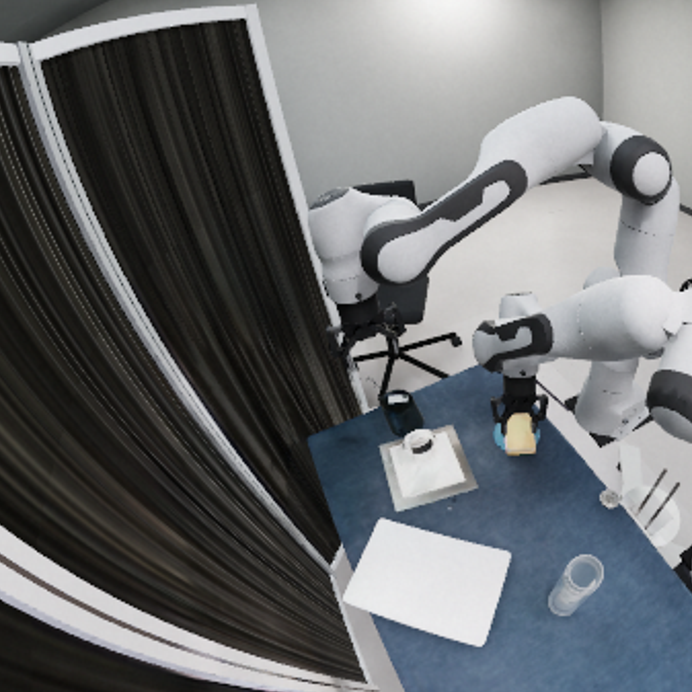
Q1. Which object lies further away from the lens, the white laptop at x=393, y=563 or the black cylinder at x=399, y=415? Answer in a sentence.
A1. It's the black cylinder.

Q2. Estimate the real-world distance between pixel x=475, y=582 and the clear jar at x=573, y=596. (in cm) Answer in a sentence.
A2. That's roughly 22.5 centimetres.

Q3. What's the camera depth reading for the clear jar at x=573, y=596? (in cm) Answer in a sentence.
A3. The camera is 45.5 centimetres from the clear jar at x=573, y=596.

